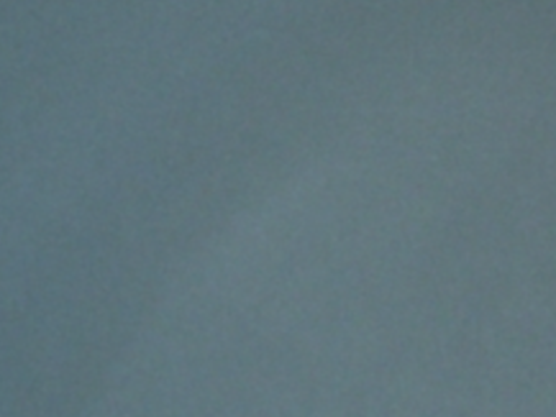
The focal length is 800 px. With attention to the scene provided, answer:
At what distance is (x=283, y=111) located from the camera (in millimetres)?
82

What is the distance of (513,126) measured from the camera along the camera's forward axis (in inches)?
3.21

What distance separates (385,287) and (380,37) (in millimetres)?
39

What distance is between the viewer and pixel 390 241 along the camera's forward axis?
9.8cm

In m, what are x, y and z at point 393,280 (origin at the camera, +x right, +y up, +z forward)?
(0.015, -0.009, 0.104)

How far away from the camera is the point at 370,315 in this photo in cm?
11.0

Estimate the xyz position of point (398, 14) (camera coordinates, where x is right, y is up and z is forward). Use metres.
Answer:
(0.012, 0.018, 0.077)

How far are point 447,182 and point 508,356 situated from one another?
1.43 inches

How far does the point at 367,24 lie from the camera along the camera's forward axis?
0.078 meters

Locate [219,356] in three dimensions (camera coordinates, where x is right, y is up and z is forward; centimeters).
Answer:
(-0.7, -1.9, 10.1)

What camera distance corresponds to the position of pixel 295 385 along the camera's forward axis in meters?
0.118

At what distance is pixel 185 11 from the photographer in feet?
0.280

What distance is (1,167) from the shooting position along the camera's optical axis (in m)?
0.087

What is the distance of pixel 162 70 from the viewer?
0.279ft

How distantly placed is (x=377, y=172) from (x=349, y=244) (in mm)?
12
